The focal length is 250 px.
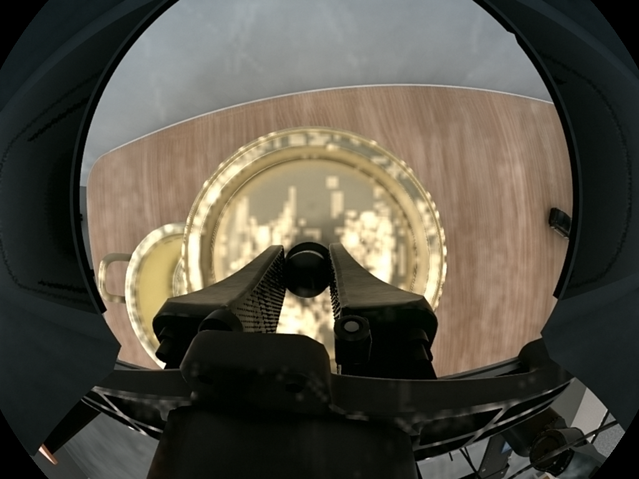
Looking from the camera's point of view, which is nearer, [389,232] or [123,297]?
[389,232]

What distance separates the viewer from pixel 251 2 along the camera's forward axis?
10.5 centimetres

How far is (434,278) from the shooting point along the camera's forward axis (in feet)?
0.459

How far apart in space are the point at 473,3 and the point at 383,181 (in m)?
0.166

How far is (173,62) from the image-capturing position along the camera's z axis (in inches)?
5.65

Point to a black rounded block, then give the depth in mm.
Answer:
[556,214], 222 mm

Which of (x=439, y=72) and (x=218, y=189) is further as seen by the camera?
(x=439, y=72)

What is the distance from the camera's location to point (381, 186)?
145 mm

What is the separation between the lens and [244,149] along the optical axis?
0.138 metres

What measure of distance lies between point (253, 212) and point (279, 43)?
14.3cm

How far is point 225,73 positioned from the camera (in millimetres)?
183

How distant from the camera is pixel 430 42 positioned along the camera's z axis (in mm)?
158

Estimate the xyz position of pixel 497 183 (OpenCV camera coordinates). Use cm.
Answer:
(21.2, -6.7, 24.0)

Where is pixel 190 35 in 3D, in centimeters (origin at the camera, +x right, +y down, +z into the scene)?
(-9.3, -14.8, 12.0)

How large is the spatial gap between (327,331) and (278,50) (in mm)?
218

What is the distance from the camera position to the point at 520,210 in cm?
24.1

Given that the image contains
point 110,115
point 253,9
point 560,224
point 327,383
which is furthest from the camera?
point 560,224

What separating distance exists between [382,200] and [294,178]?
0.053m
